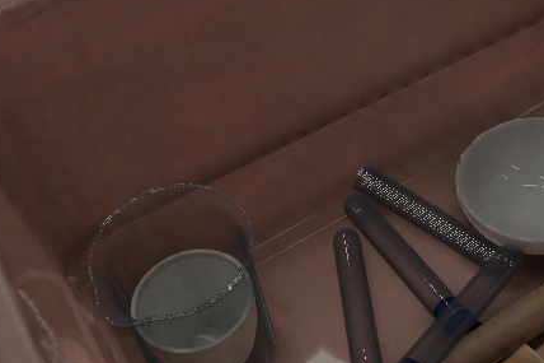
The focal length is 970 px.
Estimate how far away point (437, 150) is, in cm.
42.8
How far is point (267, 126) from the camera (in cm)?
38.2
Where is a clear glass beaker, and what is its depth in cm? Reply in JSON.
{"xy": [201, 343], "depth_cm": 33.2}
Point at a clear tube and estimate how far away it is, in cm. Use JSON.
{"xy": [371, 187], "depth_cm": 40.5}
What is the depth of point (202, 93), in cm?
35.6
